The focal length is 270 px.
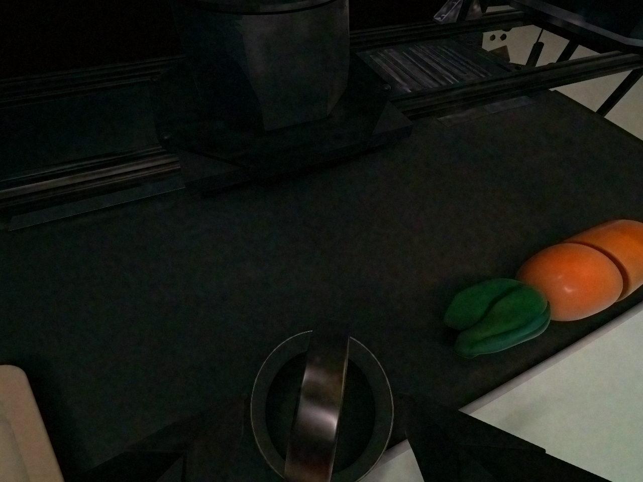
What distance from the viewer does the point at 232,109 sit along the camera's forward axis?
0.203 meters

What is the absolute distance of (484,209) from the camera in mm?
211

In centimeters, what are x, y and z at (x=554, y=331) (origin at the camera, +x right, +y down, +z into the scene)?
(13.6, 5.2, 15.8)

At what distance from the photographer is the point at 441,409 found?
0.067 metres

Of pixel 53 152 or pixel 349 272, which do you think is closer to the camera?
pixel 349 272

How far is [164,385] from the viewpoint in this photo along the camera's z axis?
138 millimetres

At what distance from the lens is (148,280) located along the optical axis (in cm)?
17.1

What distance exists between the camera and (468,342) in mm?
133

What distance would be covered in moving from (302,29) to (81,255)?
0.204 meters

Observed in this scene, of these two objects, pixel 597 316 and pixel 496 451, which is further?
pixel 597 316

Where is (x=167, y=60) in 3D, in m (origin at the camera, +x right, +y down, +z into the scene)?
(-0.178, -0.208, 0.313)

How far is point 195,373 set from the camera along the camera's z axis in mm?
141

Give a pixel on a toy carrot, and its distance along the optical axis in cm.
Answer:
(496,313), 13.5 cm

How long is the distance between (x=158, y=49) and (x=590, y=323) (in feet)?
1.705

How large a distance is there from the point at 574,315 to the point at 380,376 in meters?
0.108

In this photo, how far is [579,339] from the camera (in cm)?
15.5

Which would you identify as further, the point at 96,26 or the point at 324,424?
the point at 96,26

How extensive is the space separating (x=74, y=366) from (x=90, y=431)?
3.5 cm
